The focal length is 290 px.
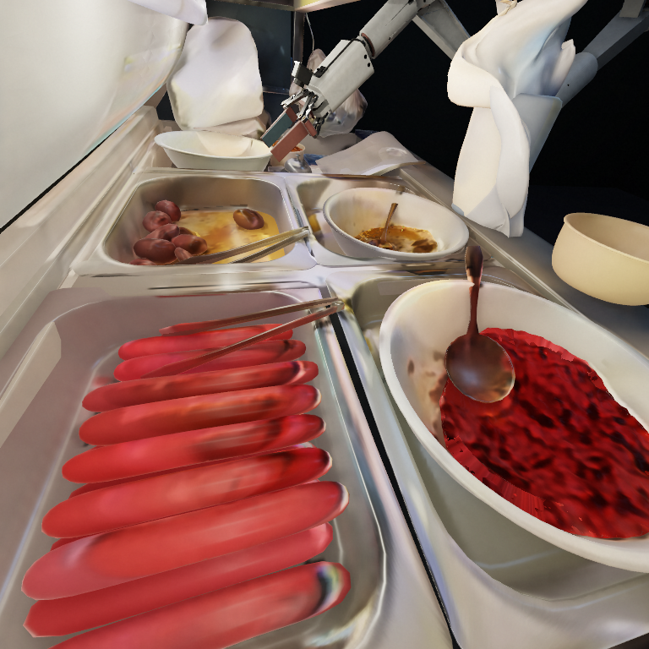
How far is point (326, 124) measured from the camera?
0.766 meters

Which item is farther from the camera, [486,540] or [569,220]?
[569,220]

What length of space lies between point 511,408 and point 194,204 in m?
0.604

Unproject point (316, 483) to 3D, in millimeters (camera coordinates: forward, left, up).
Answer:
(201, 6, -110)

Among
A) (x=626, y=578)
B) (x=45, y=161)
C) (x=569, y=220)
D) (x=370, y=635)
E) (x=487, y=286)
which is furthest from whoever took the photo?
(x=569, y=220)

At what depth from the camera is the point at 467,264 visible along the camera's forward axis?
0.328m

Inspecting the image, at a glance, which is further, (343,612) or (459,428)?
(459,428)

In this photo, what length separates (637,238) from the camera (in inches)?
14.27

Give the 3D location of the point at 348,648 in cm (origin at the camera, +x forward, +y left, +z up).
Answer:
(13.7, -1.1, -15.3)

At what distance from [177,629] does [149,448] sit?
3.93 inches

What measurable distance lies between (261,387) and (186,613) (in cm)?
14.3

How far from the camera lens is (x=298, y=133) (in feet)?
1.496

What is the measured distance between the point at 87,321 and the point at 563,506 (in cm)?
42.1

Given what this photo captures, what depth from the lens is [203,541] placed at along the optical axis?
0.548 feet

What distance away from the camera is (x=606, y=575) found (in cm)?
17.7

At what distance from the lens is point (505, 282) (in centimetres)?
37.2

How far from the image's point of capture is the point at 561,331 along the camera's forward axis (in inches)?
12.17

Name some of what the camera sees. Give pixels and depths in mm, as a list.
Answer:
- white draped form (504, 51): 372 mm
- cream bowl (623, 259): 283 mm
- red hot dog (209, 413): 226 mm
